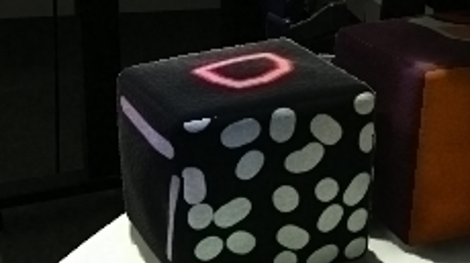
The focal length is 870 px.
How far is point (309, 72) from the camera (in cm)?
34.4
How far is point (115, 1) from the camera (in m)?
1.726
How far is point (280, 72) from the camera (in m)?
0.343
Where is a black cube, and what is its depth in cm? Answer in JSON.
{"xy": [211, 147], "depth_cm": 31.4}
